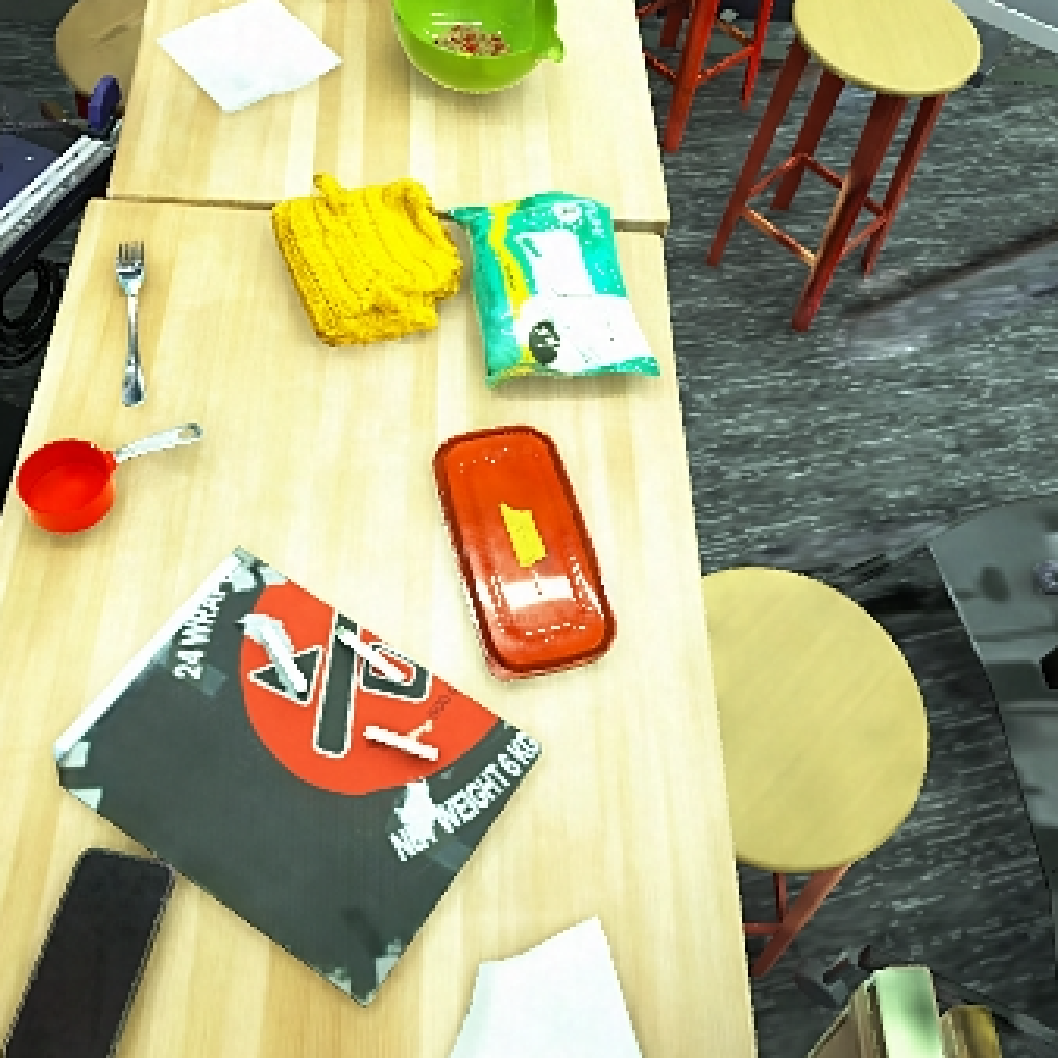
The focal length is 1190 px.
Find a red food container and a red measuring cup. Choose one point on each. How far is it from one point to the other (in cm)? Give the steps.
Red food container: pixel (543, 577), depth ≈ 101.6 cm
Red measuring cup: pixel (67, 480), depth ≈ 102.2 cm
Difference in the image plane ≈ 41.5 cm
Depth difference = 102.2 − 101.6 = 0.6 cm
Straight-line distance = √(difference in the image plane² + depth difference²) = √(41.5² + 0.6²) = 41.5 cm
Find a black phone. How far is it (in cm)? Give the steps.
Location: (54, 1040)
Edge pixels: (41, 949), (140, 983)
Size in the image = √((140 − 41)² + (983 − 949)²) = 105 px
True size ≈ 7.1 cm
Depth = focal length × true size ÷ size in the image = 1190 × 7.1 ÷ 105 = 80.5 cm
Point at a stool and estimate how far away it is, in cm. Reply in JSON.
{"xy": [881, 48], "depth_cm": 209.2}
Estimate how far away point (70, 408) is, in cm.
107.0
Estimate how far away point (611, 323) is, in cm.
116.1
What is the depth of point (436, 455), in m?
1.079
